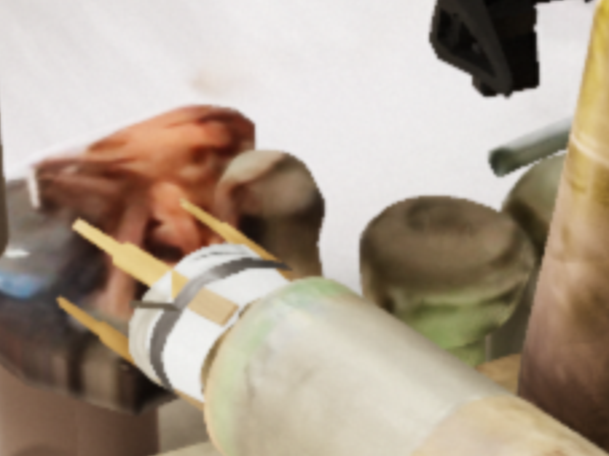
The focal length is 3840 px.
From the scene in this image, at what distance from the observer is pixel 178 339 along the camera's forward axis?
8.000 feet

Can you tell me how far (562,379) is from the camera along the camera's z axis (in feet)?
8.00

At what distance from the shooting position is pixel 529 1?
97.86 inches

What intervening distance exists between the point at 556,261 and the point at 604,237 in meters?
0.04

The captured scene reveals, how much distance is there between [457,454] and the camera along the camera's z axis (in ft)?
7.42

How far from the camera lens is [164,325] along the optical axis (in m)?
2.45

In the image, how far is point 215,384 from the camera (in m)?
2.40

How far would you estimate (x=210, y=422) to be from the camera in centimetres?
241.0

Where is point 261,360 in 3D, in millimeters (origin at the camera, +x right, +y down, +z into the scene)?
(-26, 82, 2373)

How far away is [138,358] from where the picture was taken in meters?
2.47

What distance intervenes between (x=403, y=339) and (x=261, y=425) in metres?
0.10

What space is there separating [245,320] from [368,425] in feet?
0.43

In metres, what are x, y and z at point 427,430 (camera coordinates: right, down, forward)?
(0.073, 0.120, 2.283)
